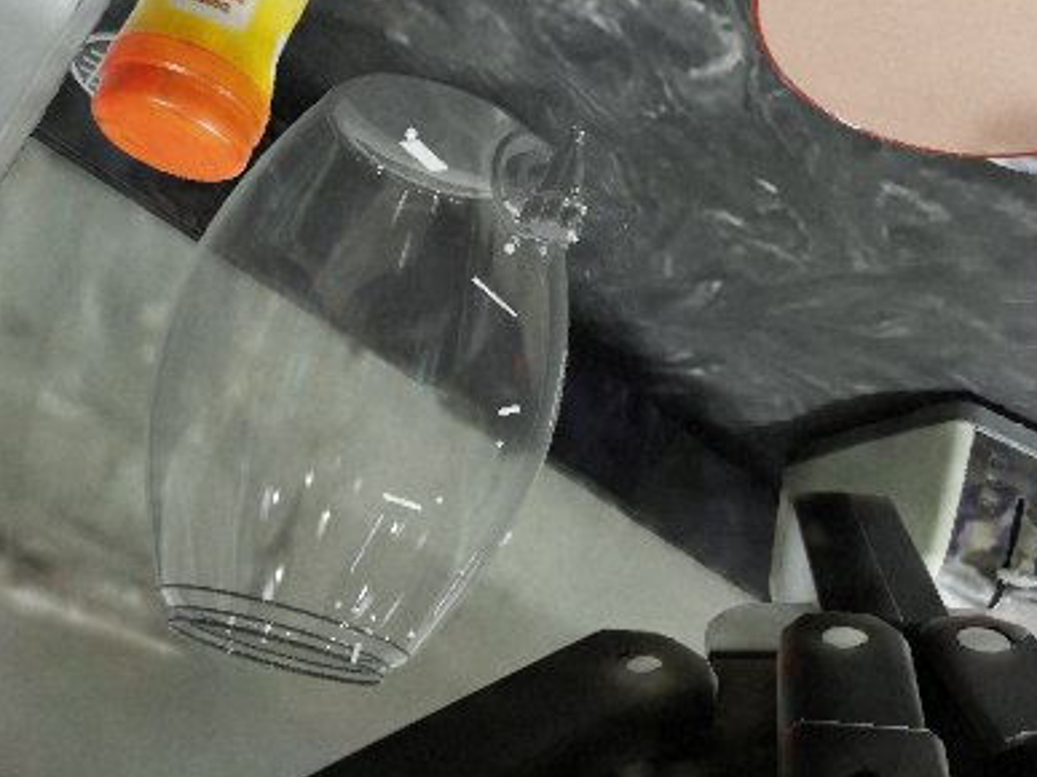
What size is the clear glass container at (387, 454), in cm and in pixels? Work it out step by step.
Real span: about 38.0 cm
Edges: (275, 666), (443, 80)
Span in the image = sqrt((443 - 275)^2 + (666 - 80)^2) = 610 px
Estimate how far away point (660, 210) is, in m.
0.959
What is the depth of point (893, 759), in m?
0.100
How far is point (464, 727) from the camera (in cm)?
11.0
